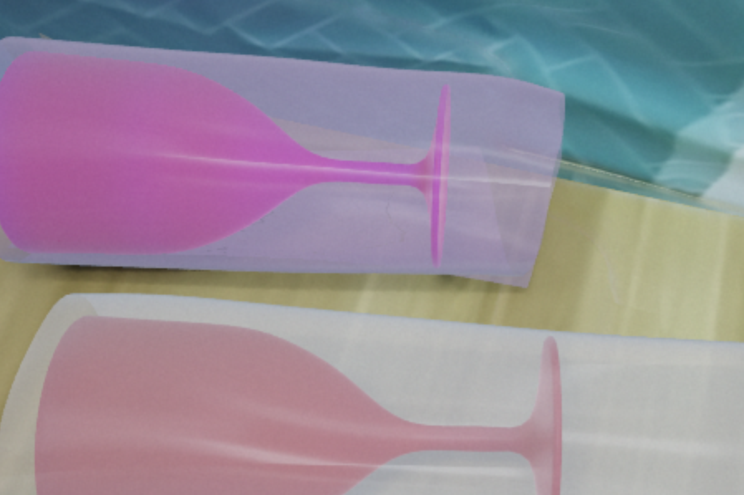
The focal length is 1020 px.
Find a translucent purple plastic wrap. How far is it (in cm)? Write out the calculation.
Pixel: (289, 126)
Edges: (252, 271), (269, 56)
Size in pixels = √((269 − 252)² + (271 − 56)²) = 216 px
True size ≈ 8.6 cm
Depth = focal length × true size ÷ size in pixels = 1020 × 8.6 ÷ 216 = 40.6 cm
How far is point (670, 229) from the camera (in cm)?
45.8
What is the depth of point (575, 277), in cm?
44.6
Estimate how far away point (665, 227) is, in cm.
45.8
